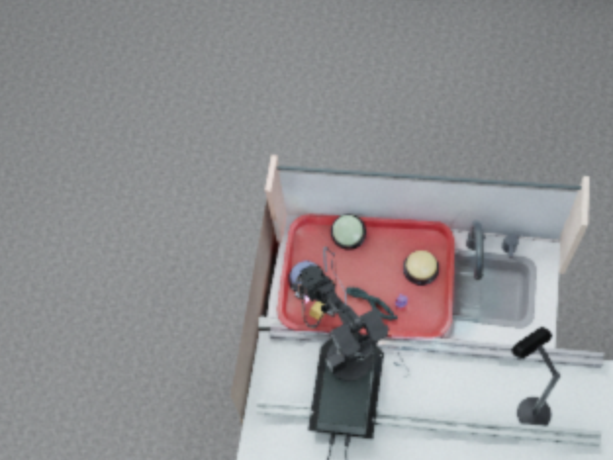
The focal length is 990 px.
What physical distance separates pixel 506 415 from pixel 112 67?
203.6cm

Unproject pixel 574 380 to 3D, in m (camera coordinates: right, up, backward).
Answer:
(0.624, -0.351, -2.268)

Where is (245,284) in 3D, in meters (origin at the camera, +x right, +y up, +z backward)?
(-0.195, -0.177, -3.202)

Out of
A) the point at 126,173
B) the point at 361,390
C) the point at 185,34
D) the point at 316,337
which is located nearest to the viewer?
the point at 361,390

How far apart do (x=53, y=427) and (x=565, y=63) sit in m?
2.114

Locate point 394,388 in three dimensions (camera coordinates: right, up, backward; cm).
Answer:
(20.5, -36.9, -228.8)

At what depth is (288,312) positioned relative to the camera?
235.9cm

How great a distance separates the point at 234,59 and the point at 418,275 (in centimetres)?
151.7

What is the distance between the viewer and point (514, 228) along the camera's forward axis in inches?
94.64

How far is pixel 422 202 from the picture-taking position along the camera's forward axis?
2.331 metres

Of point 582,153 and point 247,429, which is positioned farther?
point 582,153

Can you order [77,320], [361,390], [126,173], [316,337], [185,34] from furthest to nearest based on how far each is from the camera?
[185,34], [126,173], [77,320], [316,337], [361,390]

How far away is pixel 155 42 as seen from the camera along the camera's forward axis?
11.878 ft

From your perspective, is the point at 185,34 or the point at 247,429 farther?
the point at 185,34

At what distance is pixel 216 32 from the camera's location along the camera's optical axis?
362.3 cm

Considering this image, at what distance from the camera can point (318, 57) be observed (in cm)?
355.1

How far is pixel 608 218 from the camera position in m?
3.221

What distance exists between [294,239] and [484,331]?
51.4 centimetres

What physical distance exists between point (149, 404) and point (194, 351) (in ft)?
0.694

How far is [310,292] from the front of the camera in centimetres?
208.4

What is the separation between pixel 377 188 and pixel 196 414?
3.644ft

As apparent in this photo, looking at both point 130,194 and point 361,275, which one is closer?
point 361,275

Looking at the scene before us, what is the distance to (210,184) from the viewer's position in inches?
132.35
